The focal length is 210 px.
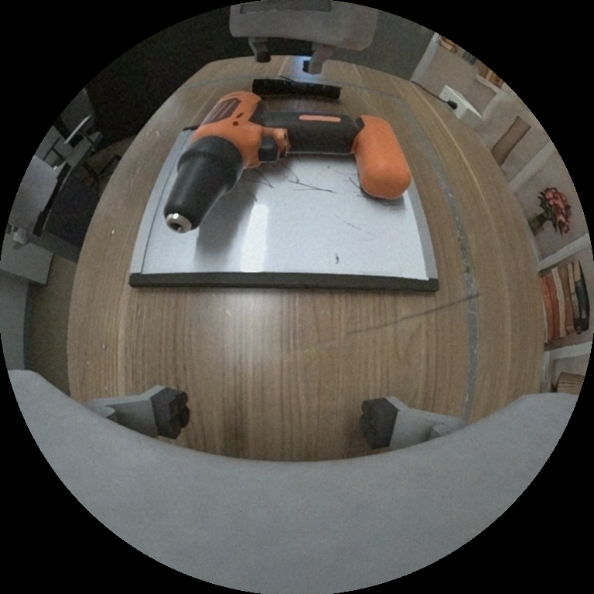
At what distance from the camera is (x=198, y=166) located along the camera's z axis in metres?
0.10

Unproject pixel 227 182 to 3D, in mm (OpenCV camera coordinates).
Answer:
(-48, -79, 121)

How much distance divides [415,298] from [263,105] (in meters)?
0.23

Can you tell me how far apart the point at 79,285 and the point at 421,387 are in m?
0.38

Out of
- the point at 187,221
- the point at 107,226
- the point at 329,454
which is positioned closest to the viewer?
the point at 187,221

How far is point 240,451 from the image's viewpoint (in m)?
0.13

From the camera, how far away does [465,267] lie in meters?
0.17

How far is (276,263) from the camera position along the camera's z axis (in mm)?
150

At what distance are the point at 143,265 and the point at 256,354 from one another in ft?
0.41

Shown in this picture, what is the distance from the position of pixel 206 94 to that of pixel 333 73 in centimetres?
27.2

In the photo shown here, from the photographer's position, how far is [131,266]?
14.0 cm

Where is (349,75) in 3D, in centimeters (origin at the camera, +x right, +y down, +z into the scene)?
(11.6, -48.5, 25.0)

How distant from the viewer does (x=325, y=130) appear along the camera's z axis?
0.14 m

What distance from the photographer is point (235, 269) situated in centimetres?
14.7

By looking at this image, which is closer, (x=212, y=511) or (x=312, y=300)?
(x=212, y=511)

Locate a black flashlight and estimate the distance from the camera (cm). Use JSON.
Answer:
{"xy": [298, 89], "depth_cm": 19.4}

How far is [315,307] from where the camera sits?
15.7cm
